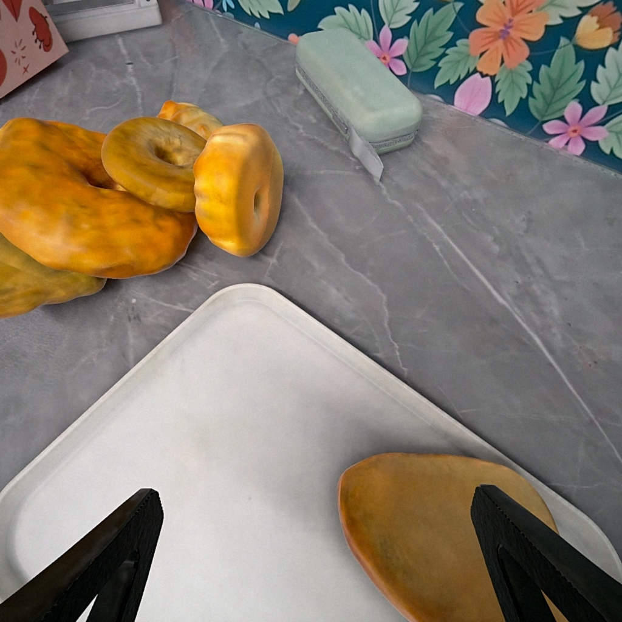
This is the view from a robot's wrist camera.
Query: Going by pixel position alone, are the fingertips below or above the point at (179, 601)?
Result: Above
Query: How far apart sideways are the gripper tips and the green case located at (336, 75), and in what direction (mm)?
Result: Right by 24 mm
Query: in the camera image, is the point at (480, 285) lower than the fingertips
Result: No
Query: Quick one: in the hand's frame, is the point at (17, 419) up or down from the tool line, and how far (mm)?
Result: Down by 57 mm
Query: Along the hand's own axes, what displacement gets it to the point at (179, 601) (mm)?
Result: Left by 71 mm, down by 120 mm and forward by 36 mm
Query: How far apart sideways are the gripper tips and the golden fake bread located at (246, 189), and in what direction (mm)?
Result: Left by 45 mm
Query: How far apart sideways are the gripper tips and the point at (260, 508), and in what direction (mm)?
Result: Left by 32 mm
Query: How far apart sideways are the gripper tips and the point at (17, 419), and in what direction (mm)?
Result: Left by 189 mm
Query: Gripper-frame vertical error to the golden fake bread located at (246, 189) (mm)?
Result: Up by 78 mm
